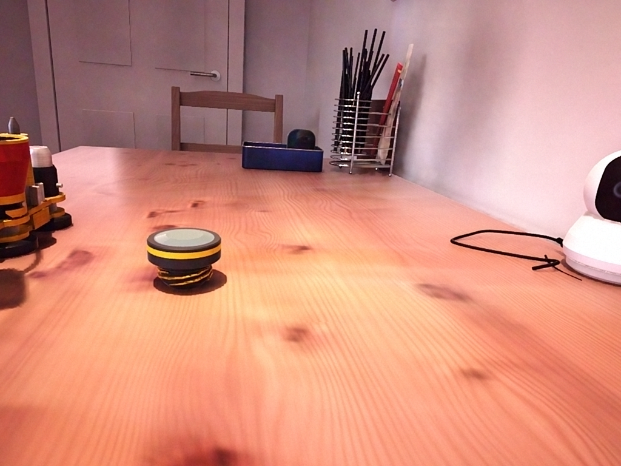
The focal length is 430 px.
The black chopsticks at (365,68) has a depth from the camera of 878mm.
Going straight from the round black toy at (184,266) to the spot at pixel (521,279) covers 287mm.
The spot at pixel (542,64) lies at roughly 566mm from the camera.
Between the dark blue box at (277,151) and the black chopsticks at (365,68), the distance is 250mm.
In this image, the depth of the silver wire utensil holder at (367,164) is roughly 938mm.
